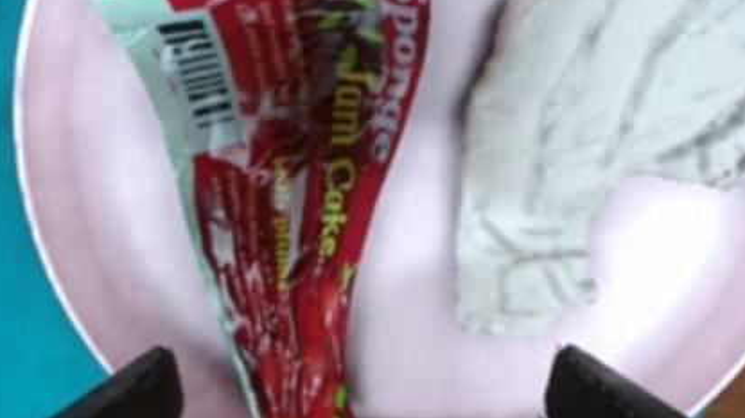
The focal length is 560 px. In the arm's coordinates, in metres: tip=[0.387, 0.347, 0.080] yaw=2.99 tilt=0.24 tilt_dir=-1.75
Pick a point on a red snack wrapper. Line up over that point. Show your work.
Red snack wrapper: at (280, 171)
Where the gripper would land: (361, 272)
Offset right in the picture ≈ -0.018 m
Offset up in the picture ≈ 0.032 m
Picture right, in the arm's axes = (cos(yaw), sin(yaw)) = (cos(2.99), sin(2.99)) = (-0.989, 0.151)
Picture up, in the arm's axes = (-sin(yaw), cos(yaw)) = (-0.151, -0.989)
Move = offset right × picture right + offset up × picture up = -0.018 × (-0.989, 0.151) + 0.032 × (-0.151, -0.989) = (0.013, -0.034) m
Goal = tip + move = (0.387, 0.347) + (0.013, -0.034) = (0.400, 0.313) m
Length of the move = √(0.013² + (-0.034)²) = 0.036 m
Lined up before the move (within 0.02 m)? 0.036 ≥ 0.02, so no
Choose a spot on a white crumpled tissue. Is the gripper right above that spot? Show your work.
White crumpled tissue: at (578, 108)
Where the gripper would land: (361, 272)
Offset right in the picture ≈ 0.046 m
Offset up in the picture ≈ 0.045 m
Picture right, in the arm's axes = (cos(yaw), sin(yaw)) = (cos(2.99), sin(2.99)) = (-0.989, 0.151)
Picture up, in the arm's axes = (-sin(yaw), cos(yaw)) = (-0.151, -0.989)
Move = offset right × picture right + offset up × picture up = 0.046 × (-0.989, 0.151) + 0.045 × (-0.151, -0.989) = (-0.052, -0.038) m
Goal = tip + move = (0.387, 0.347) + (-0.052, -0.038) = (0.335, 0.309) m
Length of the move = √((-0.052)² + (-0.038)²) = 0.064 m
Lined up (within 0.02 m)? 0.064 ≥ 0.02, so no
